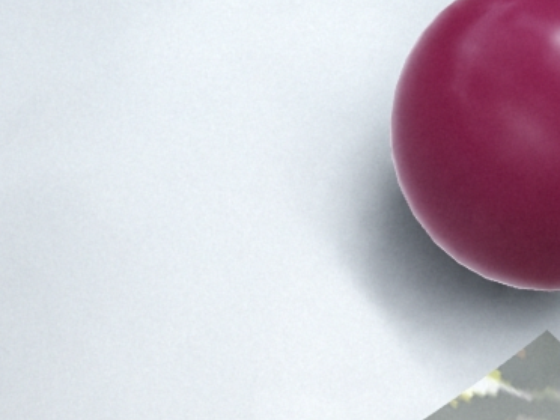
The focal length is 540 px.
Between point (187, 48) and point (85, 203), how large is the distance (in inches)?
1.86

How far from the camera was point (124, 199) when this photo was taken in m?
0.111

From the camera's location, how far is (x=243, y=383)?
8.9 centimetres

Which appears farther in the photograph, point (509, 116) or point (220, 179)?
point (220, 179)

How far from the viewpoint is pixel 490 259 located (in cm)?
6.6

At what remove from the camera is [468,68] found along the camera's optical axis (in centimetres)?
5.9

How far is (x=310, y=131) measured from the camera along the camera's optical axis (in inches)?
4.43

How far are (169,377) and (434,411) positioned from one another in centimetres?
4.5

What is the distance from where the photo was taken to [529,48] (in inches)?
2.13

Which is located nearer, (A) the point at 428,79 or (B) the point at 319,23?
(A) the point at 428,79

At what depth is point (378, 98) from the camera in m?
0.114

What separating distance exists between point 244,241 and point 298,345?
0.074ft

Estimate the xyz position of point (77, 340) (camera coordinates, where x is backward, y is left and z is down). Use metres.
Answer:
(-0.097, 0.039, 0.025)

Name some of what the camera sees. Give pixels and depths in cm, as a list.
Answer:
- magenta ball (518, 172): 5.6 cm

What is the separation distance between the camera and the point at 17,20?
151 millimetres

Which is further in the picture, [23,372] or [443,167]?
[23,372]

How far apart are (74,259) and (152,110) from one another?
39 mm

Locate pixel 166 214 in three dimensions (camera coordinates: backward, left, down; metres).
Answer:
(-0.108, 0.023, 0.001)
